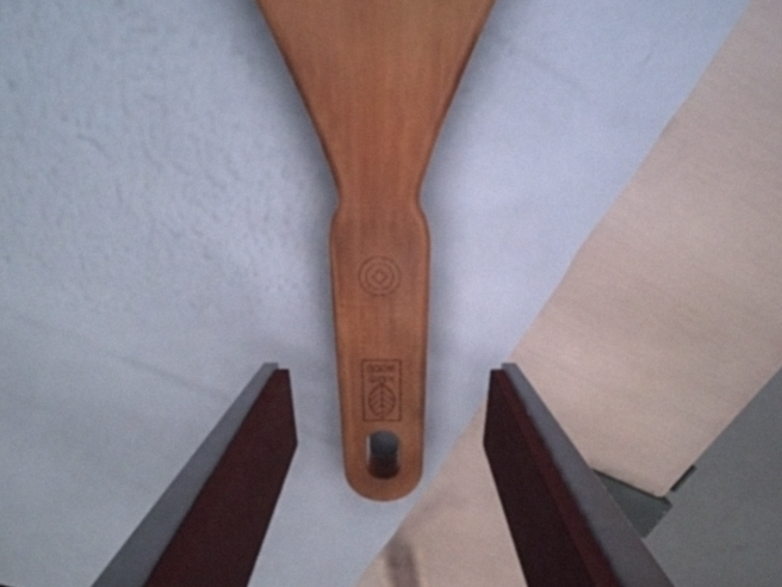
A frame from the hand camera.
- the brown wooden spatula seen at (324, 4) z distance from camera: 0.060 m
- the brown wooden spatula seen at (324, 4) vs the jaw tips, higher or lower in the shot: Higher
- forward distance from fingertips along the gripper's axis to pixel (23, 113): 0.025 m
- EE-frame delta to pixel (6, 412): Left by 0.126 m, down by 0.020 m, forward by 0.020 m
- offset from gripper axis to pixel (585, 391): Right by 0.076 m, down by 0.027 m
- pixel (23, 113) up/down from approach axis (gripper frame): Up by 0.070 m
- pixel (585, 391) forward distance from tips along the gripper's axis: 0.038 m
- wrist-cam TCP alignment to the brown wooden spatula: Left by 0.012 m, up by 0.087 m
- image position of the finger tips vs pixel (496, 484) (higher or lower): Higher
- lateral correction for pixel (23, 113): Left
